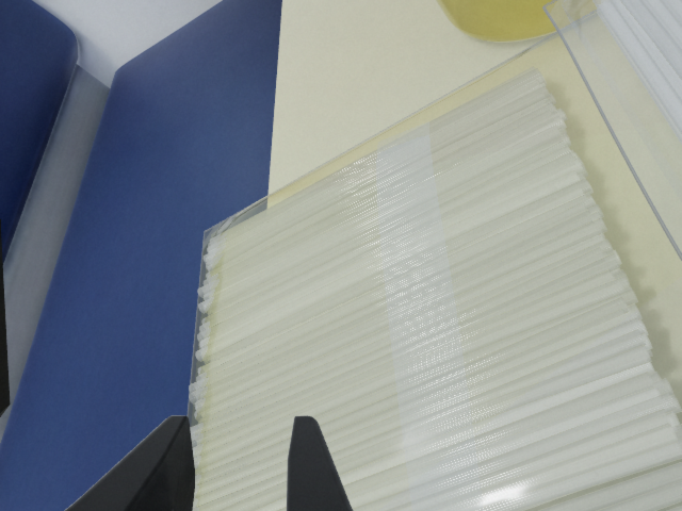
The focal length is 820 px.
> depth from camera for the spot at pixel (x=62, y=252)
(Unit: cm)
131.1cm.
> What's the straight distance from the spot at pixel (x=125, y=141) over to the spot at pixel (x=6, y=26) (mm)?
306mm.
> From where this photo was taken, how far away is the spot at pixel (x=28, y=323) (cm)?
127.4cm.
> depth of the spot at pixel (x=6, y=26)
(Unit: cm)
146.1cm.
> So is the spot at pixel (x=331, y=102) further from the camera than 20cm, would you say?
Yes.
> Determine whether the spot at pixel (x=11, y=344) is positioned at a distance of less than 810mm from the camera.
No.
